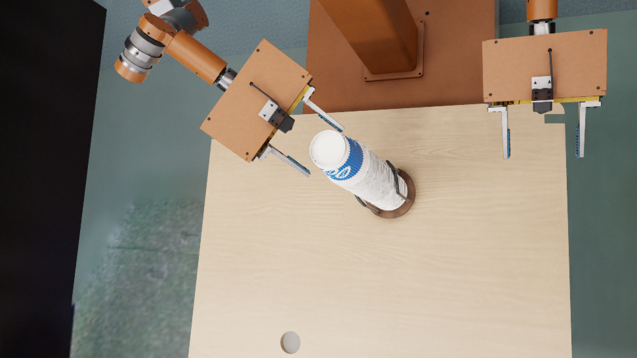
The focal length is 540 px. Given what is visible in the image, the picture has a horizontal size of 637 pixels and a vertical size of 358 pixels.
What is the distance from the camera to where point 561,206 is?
39.70 inches

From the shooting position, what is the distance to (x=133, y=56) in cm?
75.5

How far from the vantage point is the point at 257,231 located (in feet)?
4.049

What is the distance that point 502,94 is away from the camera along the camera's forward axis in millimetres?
762

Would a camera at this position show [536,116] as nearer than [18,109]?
Yes

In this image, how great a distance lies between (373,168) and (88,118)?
1.780 meters

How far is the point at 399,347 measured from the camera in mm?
1066

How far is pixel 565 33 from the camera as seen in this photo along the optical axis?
2.353 feet

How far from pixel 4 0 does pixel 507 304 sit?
1.951 m

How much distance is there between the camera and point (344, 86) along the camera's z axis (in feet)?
5.274

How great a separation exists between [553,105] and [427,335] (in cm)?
51.4

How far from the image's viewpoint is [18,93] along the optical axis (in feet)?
6.489

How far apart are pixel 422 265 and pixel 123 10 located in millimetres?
1916

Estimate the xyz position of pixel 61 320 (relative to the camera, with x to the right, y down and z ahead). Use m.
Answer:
(-1.008, 0.554, 2.098)

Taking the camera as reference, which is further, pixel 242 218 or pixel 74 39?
pixel 74 39

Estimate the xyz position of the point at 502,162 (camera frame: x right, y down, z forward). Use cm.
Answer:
(36.5, -3.2, 106.4)

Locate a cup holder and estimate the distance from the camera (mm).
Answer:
(394, 213), 1112 mm

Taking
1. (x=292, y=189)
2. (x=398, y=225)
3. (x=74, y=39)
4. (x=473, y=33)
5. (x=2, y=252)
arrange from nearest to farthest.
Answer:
1. (x=398, y=225)
2. (x=292, y=189)
3. (x=473, y=33)
4. (x=2, y=252)
5. (x=74, y=39)
